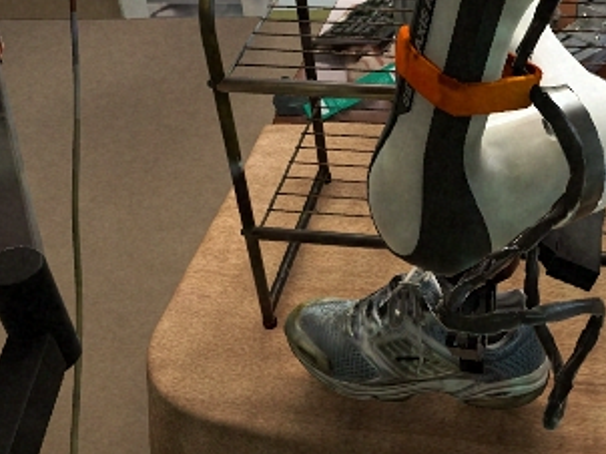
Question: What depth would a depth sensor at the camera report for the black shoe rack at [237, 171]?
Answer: Approximately 0.914 m

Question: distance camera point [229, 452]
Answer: Approximately 0.954 m

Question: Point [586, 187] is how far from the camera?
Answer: Approximately 0.561 m

